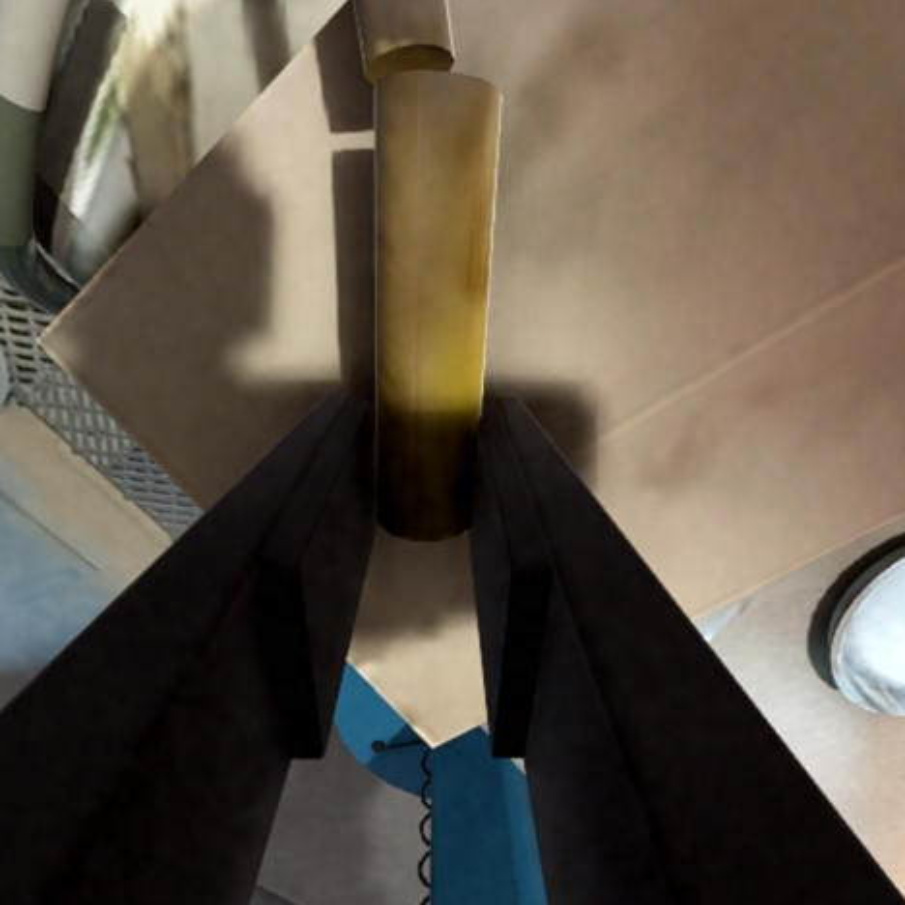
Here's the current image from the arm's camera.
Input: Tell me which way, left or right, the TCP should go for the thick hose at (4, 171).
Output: Left.
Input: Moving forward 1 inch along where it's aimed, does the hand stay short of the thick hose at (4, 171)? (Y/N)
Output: Y.
